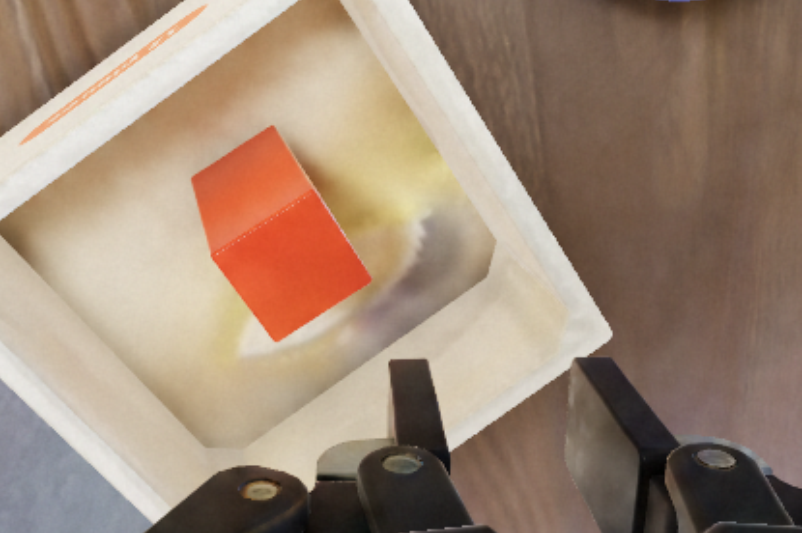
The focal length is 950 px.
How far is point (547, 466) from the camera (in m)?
0.354
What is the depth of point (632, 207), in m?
0.319
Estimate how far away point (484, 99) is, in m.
0.293
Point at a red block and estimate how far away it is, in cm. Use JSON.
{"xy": [256, 242], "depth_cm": 22.1}
